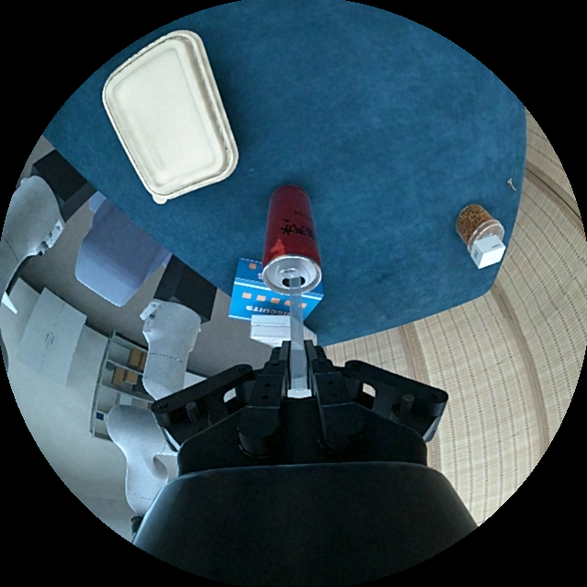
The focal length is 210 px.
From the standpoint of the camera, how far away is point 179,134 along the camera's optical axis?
0.468 ft

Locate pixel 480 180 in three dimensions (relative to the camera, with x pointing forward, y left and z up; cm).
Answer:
(20.6, -31.7, 19.2)

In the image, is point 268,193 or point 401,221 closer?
point 268,193

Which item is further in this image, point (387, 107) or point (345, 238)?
point (345, 238)

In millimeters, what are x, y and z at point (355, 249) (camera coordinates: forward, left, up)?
(351, -111, 80)

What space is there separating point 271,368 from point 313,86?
0.273 meters

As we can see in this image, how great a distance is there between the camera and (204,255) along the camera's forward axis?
0.352m

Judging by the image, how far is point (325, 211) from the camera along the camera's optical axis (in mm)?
289

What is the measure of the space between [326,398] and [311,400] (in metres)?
0.011

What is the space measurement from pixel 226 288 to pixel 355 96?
41.8 cm

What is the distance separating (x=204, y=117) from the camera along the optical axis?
13.2 cm

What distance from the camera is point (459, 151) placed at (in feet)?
0.588

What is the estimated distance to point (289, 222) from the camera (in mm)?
191

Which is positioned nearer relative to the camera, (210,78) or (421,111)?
(210,78)

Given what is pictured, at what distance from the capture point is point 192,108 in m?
0.123

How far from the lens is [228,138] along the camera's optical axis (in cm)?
15.9

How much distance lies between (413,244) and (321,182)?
21.7cm
